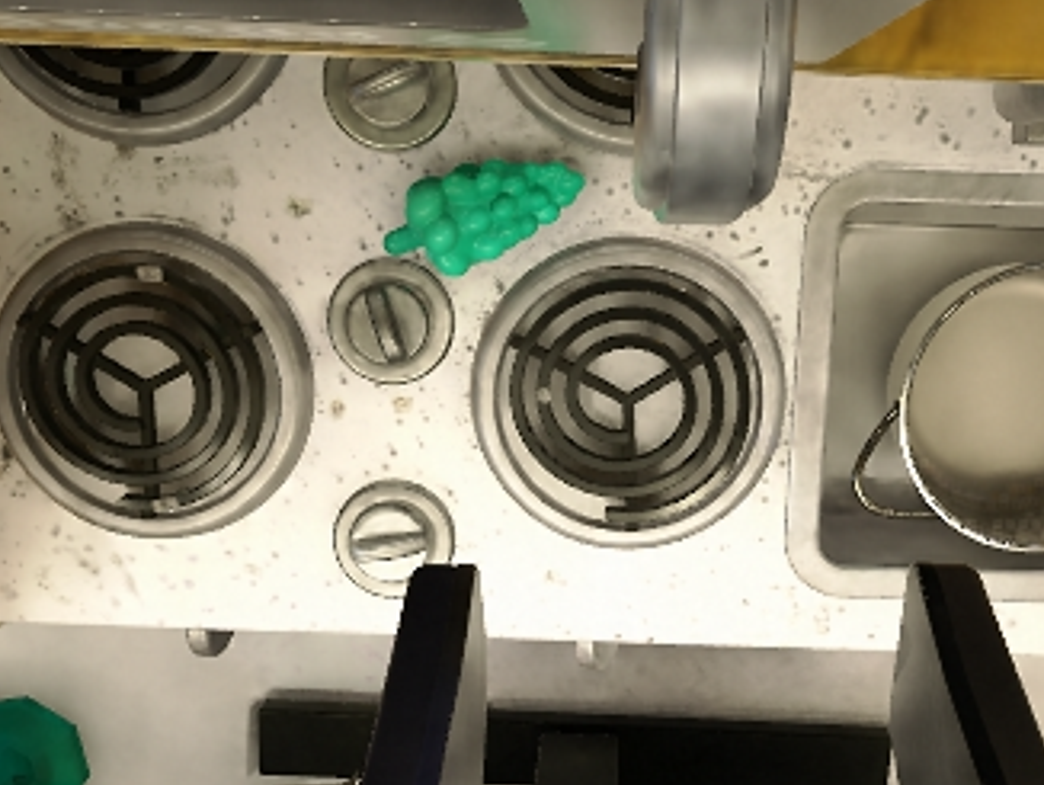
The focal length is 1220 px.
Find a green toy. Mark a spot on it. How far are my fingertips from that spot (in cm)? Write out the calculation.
Where the fingertips would meet: at (689, 624), depth ≈ 12.8 cm
Green toy: at (523, 200), depth ≈ 48.3 cm
Ahead = object depth - fingertip depth = 48.3 - 12.8 = 35.5 cm
Right of the fingertips ≈ -4.8 cm
Down from the fingertips ≈ -12.8 cm
Distance = √(ahead² + right² + down²) = √(35.5² + (-4.8)² + (-12.8)²) = 38.0 cm
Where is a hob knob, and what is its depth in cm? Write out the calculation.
Position in the image: (398, 539)
Edges: (349, 543), (428, 543)
Size in pixels = 428 - 349 = 79 px
Physical size ≈ 3.3 cm
Distance from the camera = focal length · physical size / size in pixels = 1220 · 3.3 / 79 = 51.0 cm
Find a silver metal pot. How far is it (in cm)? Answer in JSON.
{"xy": [1032, 434], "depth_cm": 59.4}
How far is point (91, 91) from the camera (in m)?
0.476
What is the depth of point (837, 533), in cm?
57.9
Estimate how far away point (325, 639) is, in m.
1.150
